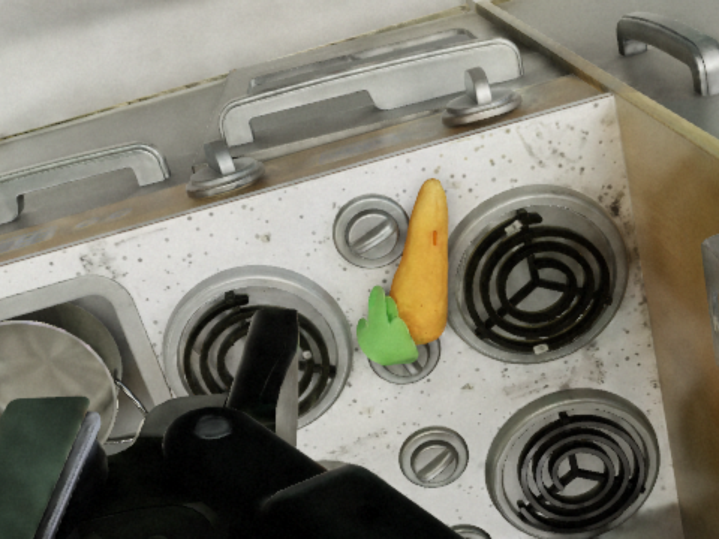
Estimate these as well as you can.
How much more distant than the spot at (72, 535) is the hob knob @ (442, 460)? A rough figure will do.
59 centimetres
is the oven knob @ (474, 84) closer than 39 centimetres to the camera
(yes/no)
no
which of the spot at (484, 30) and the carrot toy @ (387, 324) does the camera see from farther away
the spot at (484, 30)
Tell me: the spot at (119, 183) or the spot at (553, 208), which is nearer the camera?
the spot at (553, 208)
